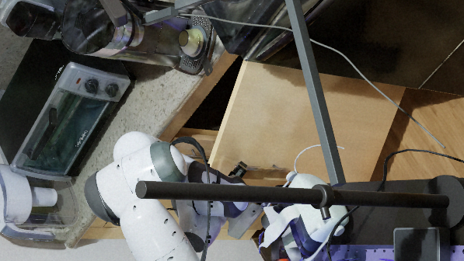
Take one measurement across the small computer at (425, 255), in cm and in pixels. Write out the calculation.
Real size ≈ 11.9 cm
Edges: (394, 257), (449, 255)
Size in pixels = √((449 - 394)² + (257 - 255)²) = 55 px
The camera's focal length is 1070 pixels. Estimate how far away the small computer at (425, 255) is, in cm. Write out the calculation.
Distance from the camera = focal length × real size / size in pixels = 1070 × 11.9 / 55 = 231.5 cm
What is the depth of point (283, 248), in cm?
254.4
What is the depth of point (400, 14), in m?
2.622
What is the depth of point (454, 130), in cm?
309.6
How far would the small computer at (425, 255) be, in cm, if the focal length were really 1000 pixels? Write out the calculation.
Distance from the camera = focal length × real size / size in pixels = 1000 × 11.9 / 55 = 216.4 cm
